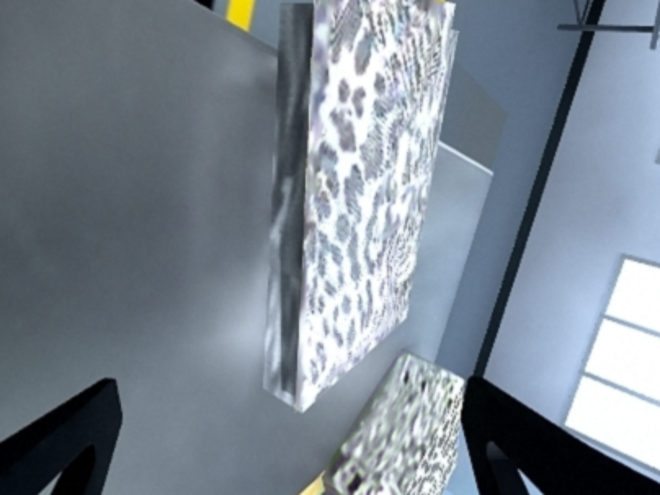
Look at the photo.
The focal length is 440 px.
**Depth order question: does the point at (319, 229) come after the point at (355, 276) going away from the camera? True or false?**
false

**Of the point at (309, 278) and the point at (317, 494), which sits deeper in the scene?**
the point at (317, 494)

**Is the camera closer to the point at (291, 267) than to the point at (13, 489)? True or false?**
false

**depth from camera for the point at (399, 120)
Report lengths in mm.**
approx. 223 mm

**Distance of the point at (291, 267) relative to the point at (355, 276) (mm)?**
approx. 41 mm

